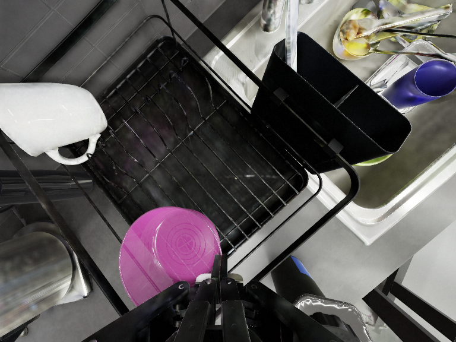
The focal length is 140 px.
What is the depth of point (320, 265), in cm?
26.1
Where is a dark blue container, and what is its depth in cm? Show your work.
Location: (425, 79)
Edges: (413, 69), (428, 101)
Span in the image = √((428 - 413)² + (101 - 69)²) = 35 px
Actual span ≈ 7.4 cm
Depth = focal length · actual span / span in the image = 140 · 7.4 / 35 = 29.6 cm
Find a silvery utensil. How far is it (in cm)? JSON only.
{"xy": [291, 4], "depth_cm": 12.9}
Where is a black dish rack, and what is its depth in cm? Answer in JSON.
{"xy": [161, 150], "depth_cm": 27.6}
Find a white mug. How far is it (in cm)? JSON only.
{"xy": [54, 115], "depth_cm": 18.1}
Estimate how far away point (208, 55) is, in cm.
29.4
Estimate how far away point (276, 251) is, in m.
0.269
